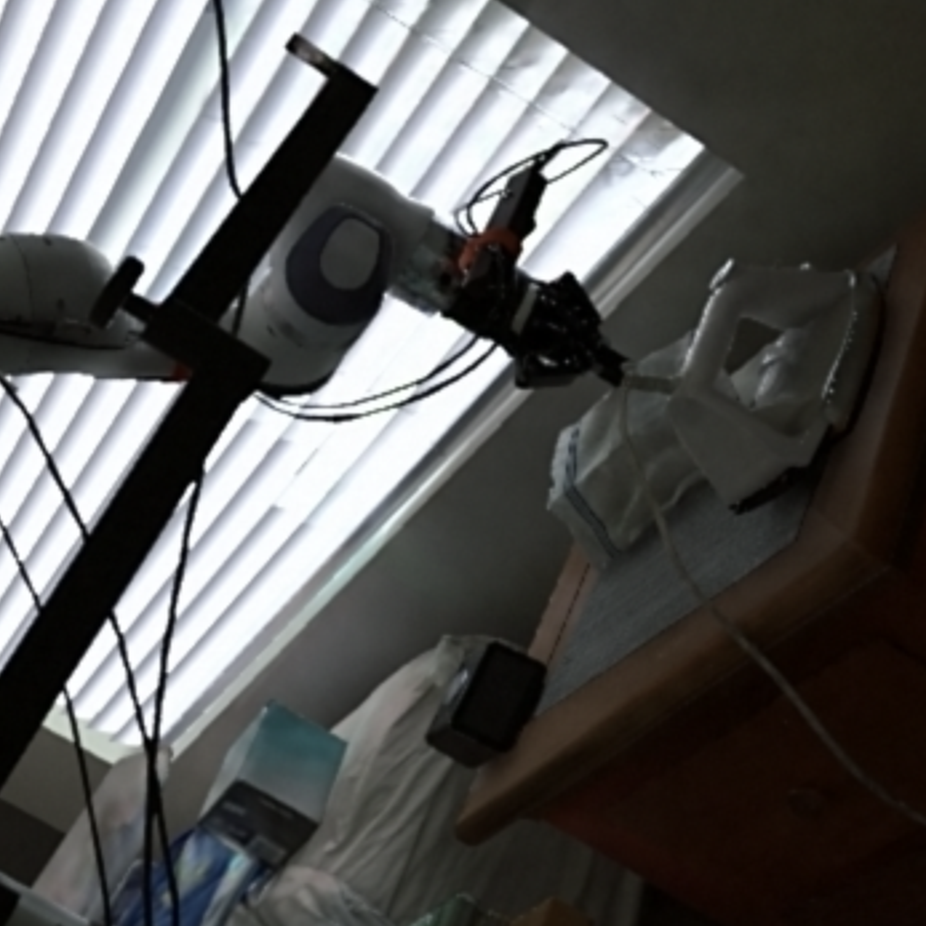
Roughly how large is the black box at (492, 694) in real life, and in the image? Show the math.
Actual size ≈ 12.2 cm
Endpoints: (459, 762), (516, 648)
Size in pixels = √((516 - 459)² + (762 - 648)²) = 127 px
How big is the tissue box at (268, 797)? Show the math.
Actual size ≈ 16.9 cm
Endpoints: (239, 853), (311, 720)
Size in pixels = √((311 - 239)² + (853 - 720)²) = 151 px
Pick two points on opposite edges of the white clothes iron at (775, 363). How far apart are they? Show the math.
Actual size ≈ 15.3 cm
Endpoints: (712, 297), (844, 437)
Size in pixels = √((844 - 712)² + (437 - 297)²) = 192 px
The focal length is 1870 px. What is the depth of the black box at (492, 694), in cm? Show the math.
Distance from the camera = focal length · actual size / size in pixels = 1870 · 12.2 / 127 = 179.6 cm
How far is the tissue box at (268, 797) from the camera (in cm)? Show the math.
Distance from the camera = focal length · actual size / size in pixels = 1870 · 16.9 / 151 = 209.3 cm
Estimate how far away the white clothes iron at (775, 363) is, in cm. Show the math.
Distance from the camera = focal length · actual size / size in pixels = 1870 · 15.3 / 192 = 149.0 cm
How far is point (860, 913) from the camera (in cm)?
171.4
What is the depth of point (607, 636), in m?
1.671
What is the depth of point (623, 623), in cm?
165.3
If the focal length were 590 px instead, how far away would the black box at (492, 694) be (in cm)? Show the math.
Distance from the camera = focal length · actual size / size in pixels = 590 · 12.2 / 127 = 56.7 cm
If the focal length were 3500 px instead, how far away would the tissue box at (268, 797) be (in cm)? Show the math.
Distance from the camera = focal length · actual size / size in pixels = 3500 · 16.9 / 151 = 391.7 cm
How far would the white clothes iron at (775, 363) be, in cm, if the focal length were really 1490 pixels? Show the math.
Distance from the camera = focal length · actual size / size in pixels = 1490 · 15.3 / 192 = 118.7 cm
